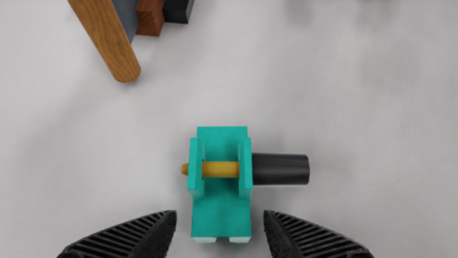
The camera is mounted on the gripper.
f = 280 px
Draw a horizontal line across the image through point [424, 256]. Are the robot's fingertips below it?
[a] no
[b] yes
[a] no
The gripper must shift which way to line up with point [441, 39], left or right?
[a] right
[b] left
[a] right
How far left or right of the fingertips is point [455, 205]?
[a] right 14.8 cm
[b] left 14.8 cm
[a] right 14.8 cm
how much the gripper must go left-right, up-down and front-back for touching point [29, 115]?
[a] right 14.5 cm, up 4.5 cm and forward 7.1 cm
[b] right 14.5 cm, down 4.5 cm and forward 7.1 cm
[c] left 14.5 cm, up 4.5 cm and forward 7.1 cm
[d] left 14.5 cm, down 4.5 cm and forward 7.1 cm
[c] left 14.5 cm, up 4.5 cm and forward 7.1 cm
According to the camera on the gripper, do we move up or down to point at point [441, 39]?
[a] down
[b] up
[b] up
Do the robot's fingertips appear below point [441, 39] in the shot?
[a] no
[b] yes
[b] yes
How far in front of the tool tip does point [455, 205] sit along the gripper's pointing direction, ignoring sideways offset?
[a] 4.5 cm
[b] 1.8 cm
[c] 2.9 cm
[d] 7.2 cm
[c] 2.9 cm
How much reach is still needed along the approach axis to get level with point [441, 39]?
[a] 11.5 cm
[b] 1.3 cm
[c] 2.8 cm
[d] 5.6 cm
[a] 11.5 cm
